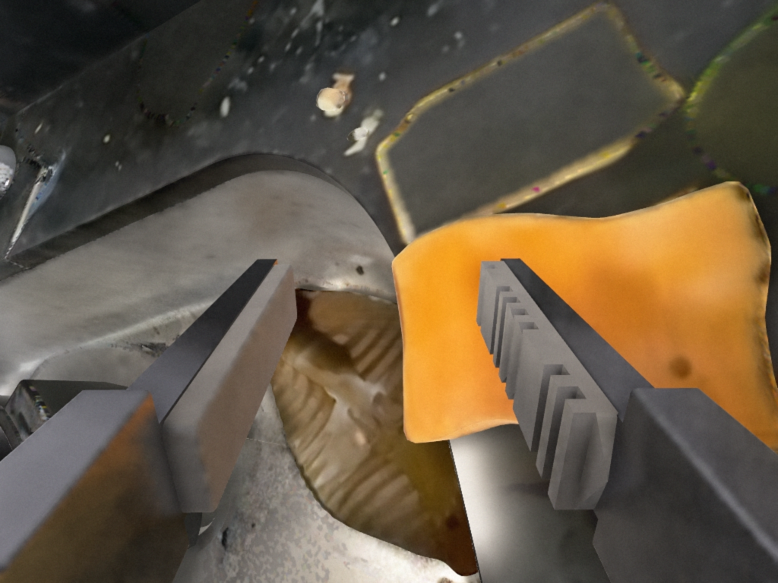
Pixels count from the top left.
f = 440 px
### Along the direction of approach, how far does the spot at pixel (194, 562) lie ahead of the tips? Use mm. Digits only.
173

### Tell the distance of the fingers tips to the spot at pixel (767, 416). Use mm. Digits only.
110

### How far to go forward till I'm level with the spot at pixel (164, 338)? Use mm. Digits only.
297

### What left/right and up/down correction puts the spot at pixel (194, 562) dead ahead of the jaws? Use mm.
160 to the left, 317 down

